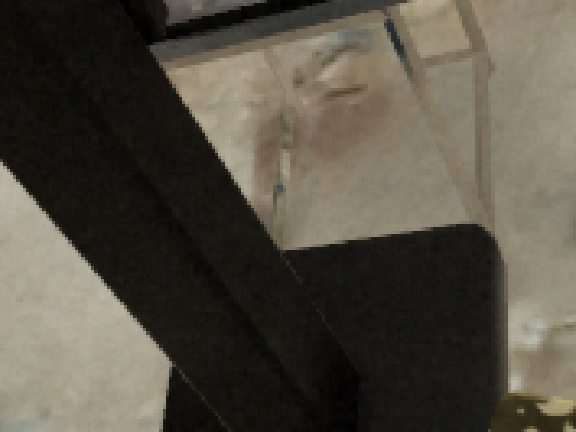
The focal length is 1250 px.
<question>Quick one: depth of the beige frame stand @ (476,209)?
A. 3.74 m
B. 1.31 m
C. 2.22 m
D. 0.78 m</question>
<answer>C. 2.22 m</answer>
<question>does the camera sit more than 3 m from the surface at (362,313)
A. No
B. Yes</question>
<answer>A. No</answer>
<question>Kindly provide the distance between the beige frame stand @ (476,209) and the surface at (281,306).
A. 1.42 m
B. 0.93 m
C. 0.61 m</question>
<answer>C. 0.61 m</answer>
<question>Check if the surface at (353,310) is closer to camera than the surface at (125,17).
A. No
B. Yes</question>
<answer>A. No</answer>
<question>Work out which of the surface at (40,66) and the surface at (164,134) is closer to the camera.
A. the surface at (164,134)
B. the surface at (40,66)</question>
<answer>B. the surface at (40,66)</answer>
